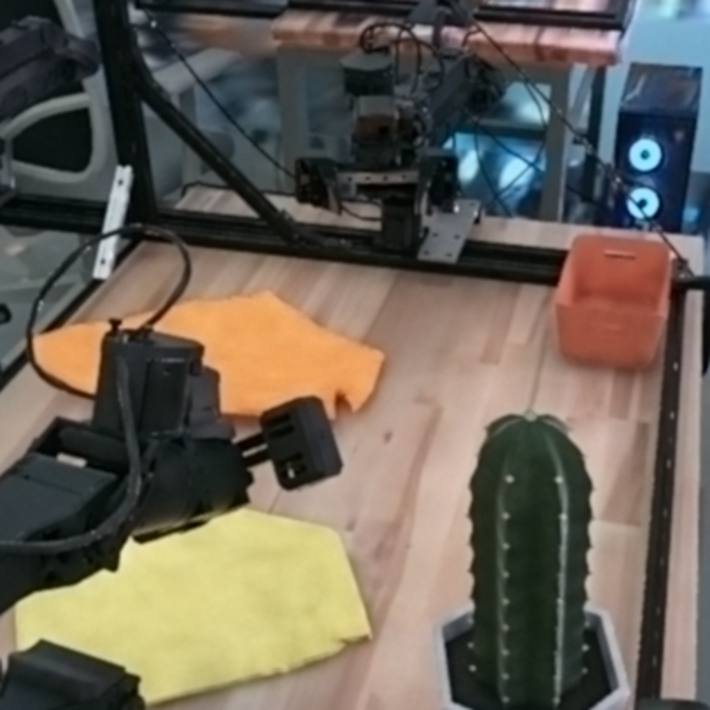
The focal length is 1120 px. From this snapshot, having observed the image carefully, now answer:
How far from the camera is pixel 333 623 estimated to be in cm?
94.8

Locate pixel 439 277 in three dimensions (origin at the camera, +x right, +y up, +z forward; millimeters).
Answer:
(111, 101, 1468)

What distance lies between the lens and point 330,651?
920 millimetres

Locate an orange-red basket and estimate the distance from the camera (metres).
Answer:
(633, 309), 1.380 metres

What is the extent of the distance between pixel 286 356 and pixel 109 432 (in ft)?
2.004

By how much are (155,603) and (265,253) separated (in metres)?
0.664

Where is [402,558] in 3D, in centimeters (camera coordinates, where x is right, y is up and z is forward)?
(4.3, -18.6, 101.9)

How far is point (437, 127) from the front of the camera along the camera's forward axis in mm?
1484

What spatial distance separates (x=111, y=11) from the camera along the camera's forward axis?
4.601ft

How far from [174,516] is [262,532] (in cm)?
31.2

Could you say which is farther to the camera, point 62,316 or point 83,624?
point 62,316

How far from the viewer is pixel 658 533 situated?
3.328 feet

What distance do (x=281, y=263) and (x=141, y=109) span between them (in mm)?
271

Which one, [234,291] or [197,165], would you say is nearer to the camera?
[234,291]

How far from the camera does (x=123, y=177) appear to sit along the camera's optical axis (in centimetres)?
151.5

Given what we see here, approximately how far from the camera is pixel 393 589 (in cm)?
98.5

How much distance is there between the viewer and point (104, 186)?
2.535m

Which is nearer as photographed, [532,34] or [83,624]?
[83,624]
